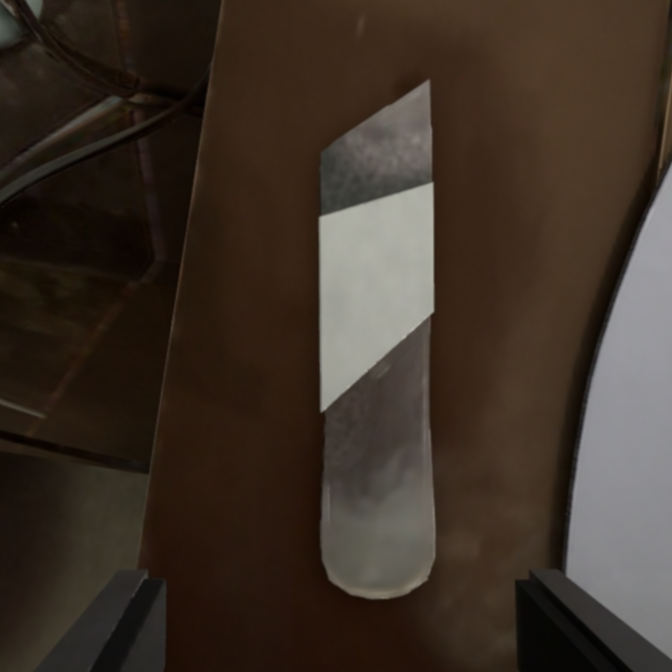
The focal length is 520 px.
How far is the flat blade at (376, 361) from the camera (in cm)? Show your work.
Physical span: about 13.5 cm
Edge pixels: (376, 113), (377, 598)
Span in pixels = sqrt((377 - 376)^2 + (598 - 113)^2) = 485 px
Distance = focal length * physical span / span in pixels = 520 * 13.5 / 485 = 14.5 cm
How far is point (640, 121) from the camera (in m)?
0.146
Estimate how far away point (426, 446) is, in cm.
14.5
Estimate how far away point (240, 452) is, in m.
0.148
